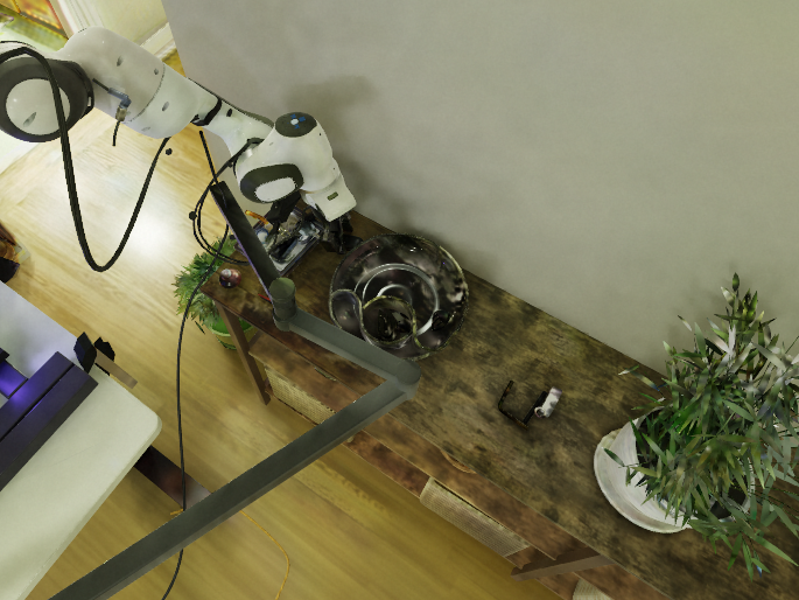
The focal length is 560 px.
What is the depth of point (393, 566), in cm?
154.8
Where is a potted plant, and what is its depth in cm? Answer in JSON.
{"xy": [657, 473], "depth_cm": 66.3}
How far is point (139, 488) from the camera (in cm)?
166.4
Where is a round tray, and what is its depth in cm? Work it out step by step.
Pixel: (400, 263)
Endpoints: (340, 262), (462, 323)
Span in the image = √((462 − 340)² + (323 − 262)²) = 136 px
Real span ≈ 27.6 cm
Depth = focal length × real span / span in the image = 560 × 27.6 / 136 = 113.6 cm
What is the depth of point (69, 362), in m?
0.94
